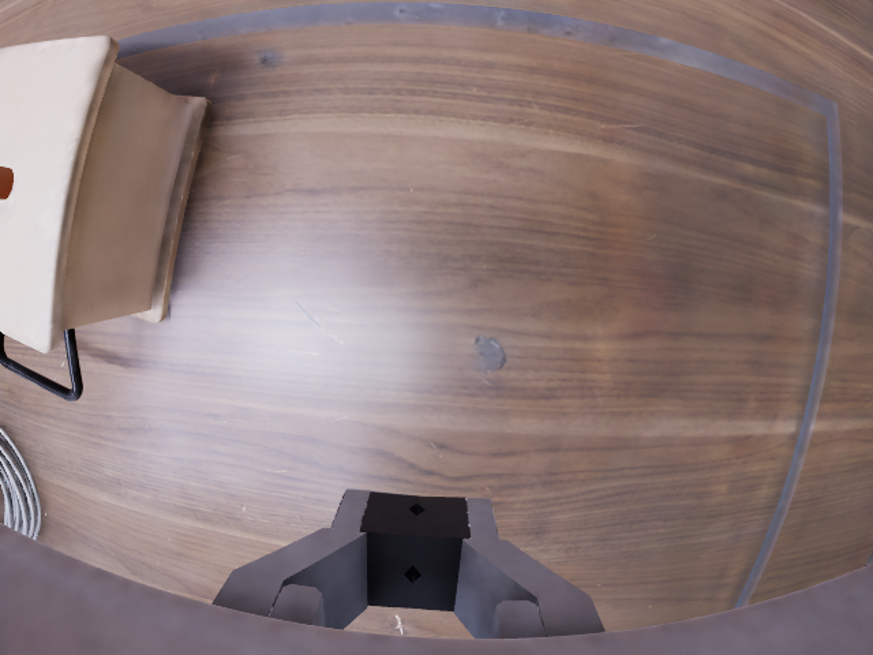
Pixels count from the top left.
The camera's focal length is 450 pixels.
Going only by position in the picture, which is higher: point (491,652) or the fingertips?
The fingertips.

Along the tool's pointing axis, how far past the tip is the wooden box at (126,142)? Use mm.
About 112 mm.

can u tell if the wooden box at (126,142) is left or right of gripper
Left.

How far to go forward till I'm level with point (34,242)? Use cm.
About 6.8 cm.

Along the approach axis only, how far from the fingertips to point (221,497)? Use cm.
About 17.9 cm.

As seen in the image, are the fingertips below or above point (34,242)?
Below.

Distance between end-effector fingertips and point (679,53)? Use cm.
About 31.7 cm.

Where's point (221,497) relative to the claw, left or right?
Left.

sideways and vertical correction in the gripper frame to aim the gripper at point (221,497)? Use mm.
Left: 152 mm / down: 110 mm.

